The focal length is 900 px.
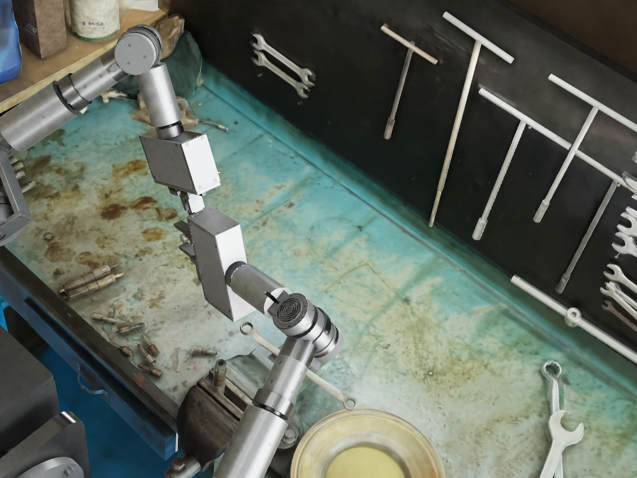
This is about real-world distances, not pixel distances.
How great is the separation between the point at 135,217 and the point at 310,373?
0.513 m

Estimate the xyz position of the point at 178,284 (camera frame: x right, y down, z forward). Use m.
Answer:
(-0.250, 0.082, 1.609)

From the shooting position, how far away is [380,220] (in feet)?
5.817

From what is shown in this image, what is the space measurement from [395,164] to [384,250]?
166 millimetres

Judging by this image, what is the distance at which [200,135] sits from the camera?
133.6 cm

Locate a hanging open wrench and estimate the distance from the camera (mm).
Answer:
[611, 293], 1484 mm

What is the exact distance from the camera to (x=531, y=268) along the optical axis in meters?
1.600

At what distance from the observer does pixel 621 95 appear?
1.289 m

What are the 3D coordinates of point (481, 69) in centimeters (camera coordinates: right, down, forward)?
(26.0, -27.0, 143.1)

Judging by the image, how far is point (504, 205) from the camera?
5.119ft

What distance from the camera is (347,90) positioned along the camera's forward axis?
1669 millimetres

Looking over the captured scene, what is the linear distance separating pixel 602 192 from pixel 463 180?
0.877ft

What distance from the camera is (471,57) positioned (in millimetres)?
1433

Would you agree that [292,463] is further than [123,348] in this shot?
No

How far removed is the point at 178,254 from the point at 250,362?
0.370m

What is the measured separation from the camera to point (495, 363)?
62.63 inches

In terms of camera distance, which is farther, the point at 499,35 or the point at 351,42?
the point at 351,42
